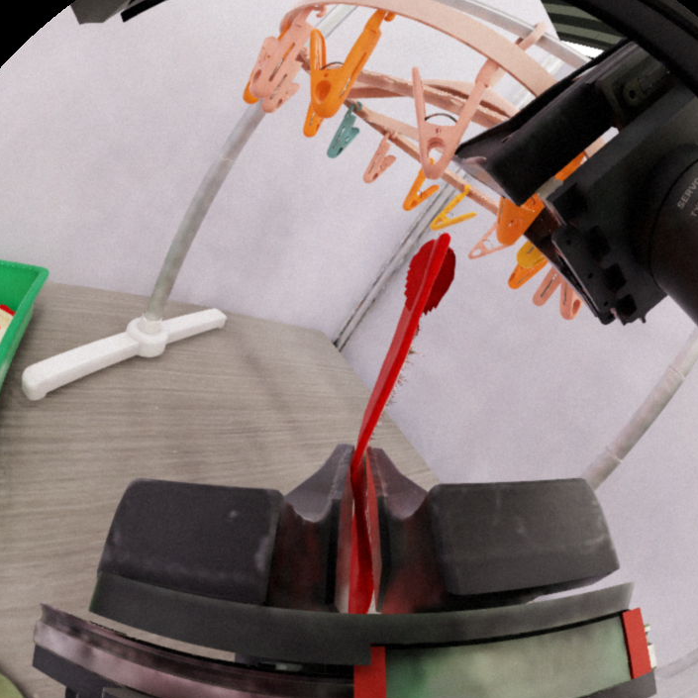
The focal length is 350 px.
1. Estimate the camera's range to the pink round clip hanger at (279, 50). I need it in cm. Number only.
15.9
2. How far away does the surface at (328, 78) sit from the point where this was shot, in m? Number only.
0.136
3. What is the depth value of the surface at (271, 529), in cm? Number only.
3.0
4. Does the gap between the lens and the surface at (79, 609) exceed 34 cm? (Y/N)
N
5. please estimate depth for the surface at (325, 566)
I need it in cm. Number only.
6.2
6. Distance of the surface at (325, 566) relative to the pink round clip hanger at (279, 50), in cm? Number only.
25.1
